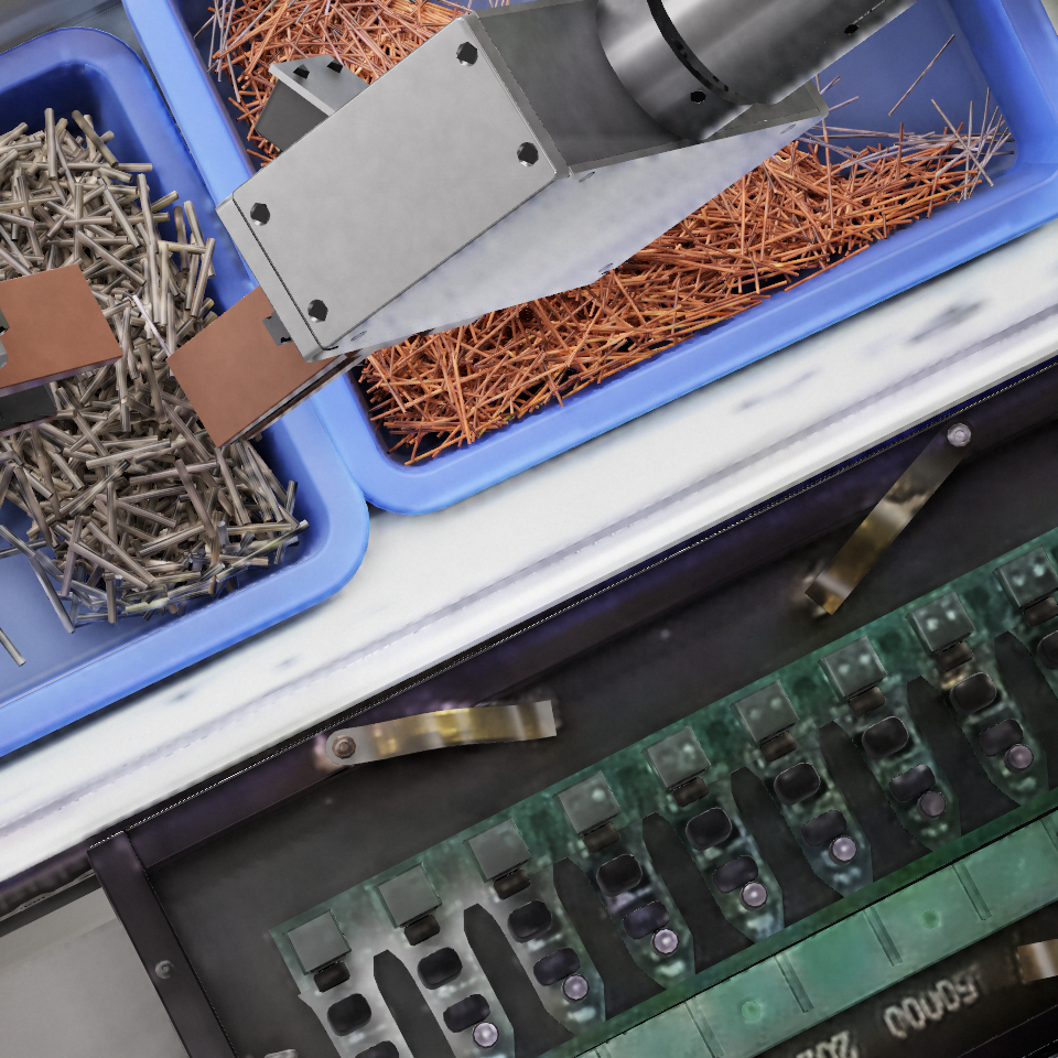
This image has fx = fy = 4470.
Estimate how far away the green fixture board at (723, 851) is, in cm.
125.2
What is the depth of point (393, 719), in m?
1.256
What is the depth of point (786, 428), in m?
1.283
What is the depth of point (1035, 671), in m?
1.275
